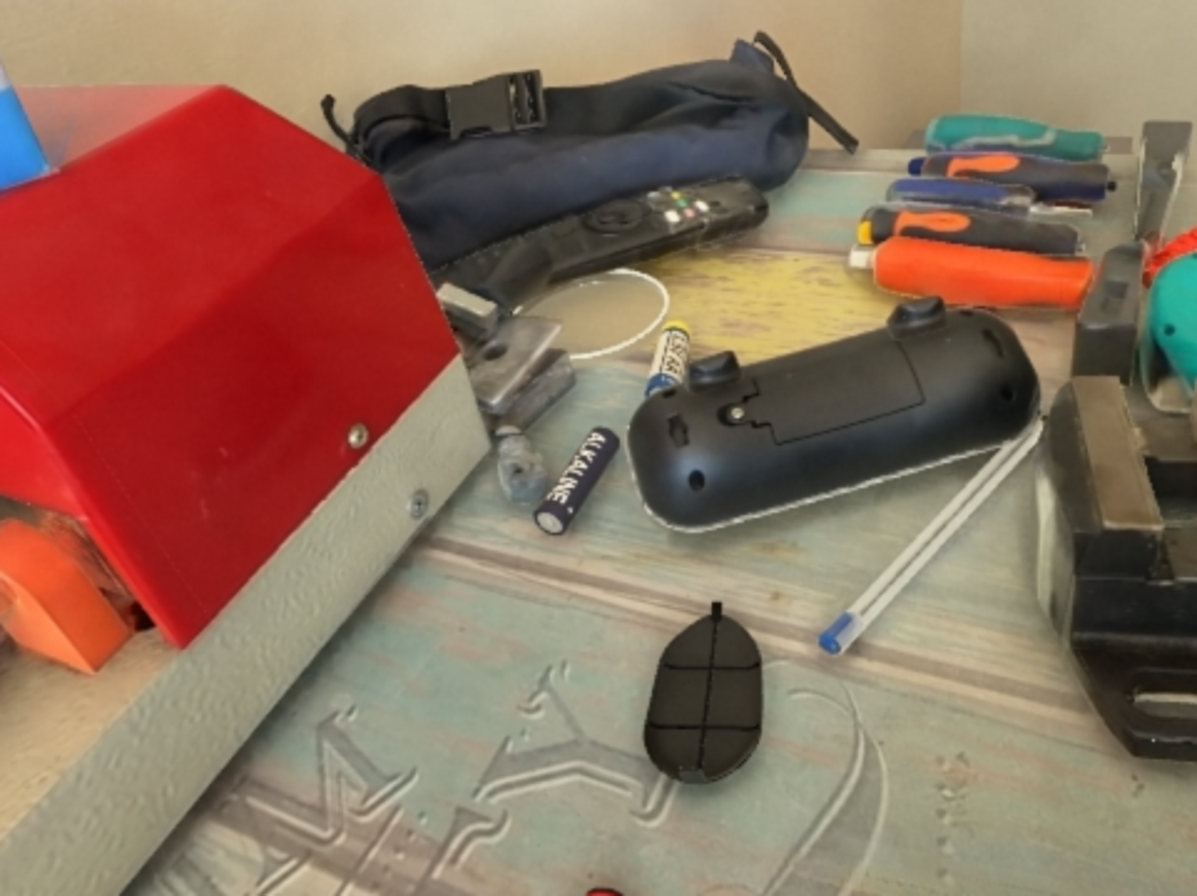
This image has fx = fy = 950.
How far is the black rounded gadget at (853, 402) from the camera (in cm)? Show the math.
True size ≈ 15.0 cm
Edges: (629, 465), (1027, 354)
Size in pixels = √((1027 - 629)² + (465 - 354)²) = 413 px
Depth = focal length × true size / size in pixels = 950 × 15.0 / 413 = 34.5 cm
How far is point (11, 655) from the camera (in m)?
0.28
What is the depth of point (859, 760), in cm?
26.6
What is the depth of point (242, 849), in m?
0.27
